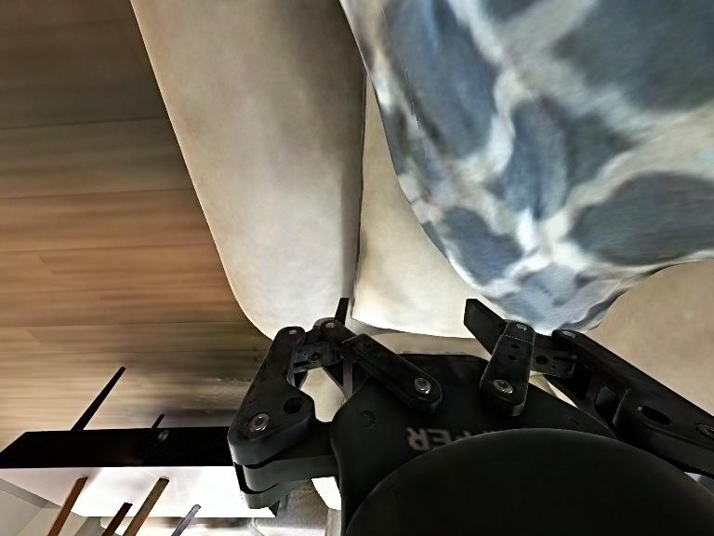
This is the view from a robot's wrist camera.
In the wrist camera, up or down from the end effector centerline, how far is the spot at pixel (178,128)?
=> Up by 6.4 in.
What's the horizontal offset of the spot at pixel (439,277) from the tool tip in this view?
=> Right by 2.5 in.
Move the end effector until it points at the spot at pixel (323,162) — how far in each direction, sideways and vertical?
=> Left by 3.3 in, up by 5.1 in.
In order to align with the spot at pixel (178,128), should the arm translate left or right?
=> Left.
